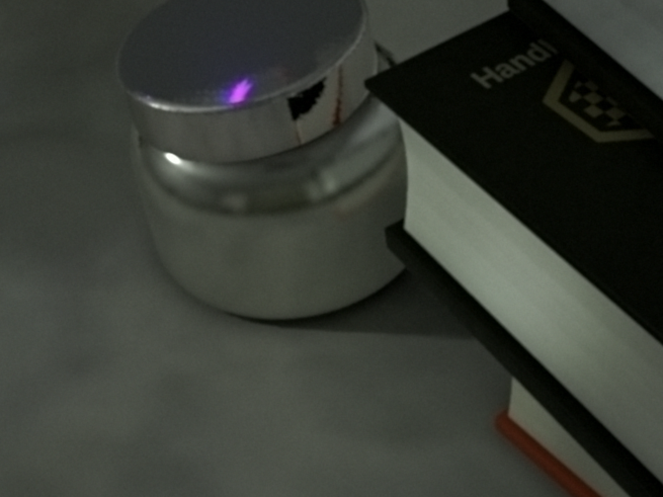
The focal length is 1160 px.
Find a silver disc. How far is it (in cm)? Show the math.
Position in the image: (231, 103)
Edge pixels: (127, 105), (370, 24)
Span in pixels = √((370 - 127)² + (105 - 24)²) = 256 px
Physical span ≈ 6.0 cm
Distance from the camera = focal length · physical span / span in pixels = 1160 · 6.0 / 256 = 27.2 cm
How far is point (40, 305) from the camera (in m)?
0.312
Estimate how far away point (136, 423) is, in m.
0.277
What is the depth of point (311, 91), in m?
0.261
